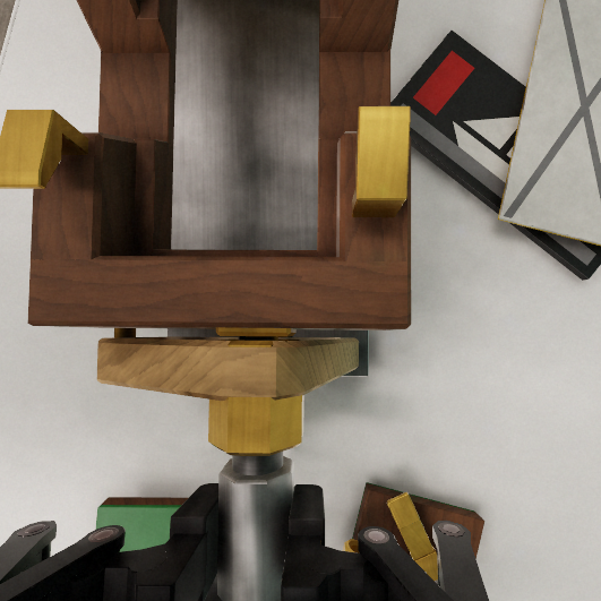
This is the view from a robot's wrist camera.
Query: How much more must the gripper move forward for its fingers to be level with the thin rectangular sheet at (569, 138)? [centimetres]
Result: 4.2 centimetres
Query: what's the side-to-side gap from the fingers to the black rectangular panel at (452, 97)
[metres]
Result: Right: 0.081 metres
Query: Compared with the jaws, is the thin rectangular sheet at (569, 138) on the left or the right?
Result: Right
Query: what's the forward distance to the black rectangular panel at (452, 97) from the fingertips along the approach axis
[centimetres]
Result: 4.4 centimetres
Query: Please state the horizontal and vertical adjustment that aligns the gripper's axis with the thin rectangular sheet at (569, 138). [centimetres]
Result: Right: 13.3 centimetres, up: 14.5 centimetres
